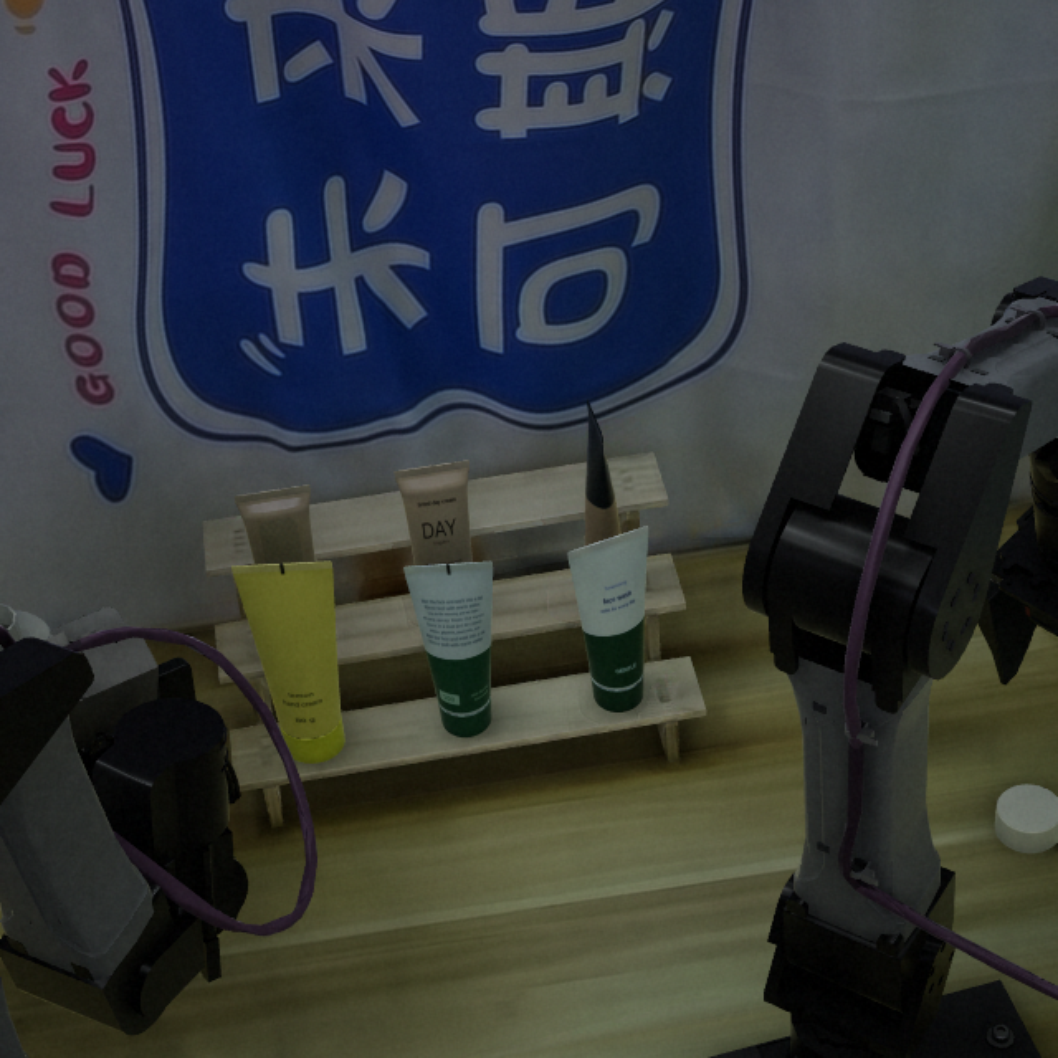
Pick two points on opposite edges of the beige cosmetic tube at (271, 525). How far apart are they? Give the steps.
Actual size ≈ 3.9 cm
Edges: (244, 528), (310, 523)
Size in the image = √((310 − 244)² + (528 − 523)²) = 66 px
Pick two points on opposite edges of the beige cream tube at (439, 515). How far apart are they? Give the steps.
Actual size ≈ 3.7 cm
Edges: (406, 520), (467, 511)
Size in the image = √((467 − 406)² + (520 − 511)²) = 62 px
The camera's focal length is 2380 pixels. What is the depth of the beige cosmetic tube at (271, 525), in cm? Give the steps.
Depth = focal length × actual size ÷ size in the image = 2380 × 3.9 ÷ 66 = 140.6 cm
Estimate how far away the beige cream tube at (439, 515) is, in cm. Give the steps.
Depth = focal length × actual size ÷ size in the image = 2380 × 3.7 ÷ 62 = 142.0 cm
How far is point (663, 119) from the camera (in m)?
1.430
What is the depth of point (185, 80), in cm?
135.9
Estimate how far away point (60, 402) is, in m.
1.487
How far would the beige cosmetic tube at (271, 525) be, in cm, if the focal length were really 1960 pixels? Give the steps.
Depth = focal length × actual size ÷ size in the image = 1960 × 3.9 ÷ 66 = 115.8 cm
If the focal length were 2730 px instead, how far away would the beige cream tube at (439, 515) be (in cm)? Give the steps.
Depth = focal length × actual size ÷ size in the image = 2730 × 3.7 ÷ 62 = 162.9 cm
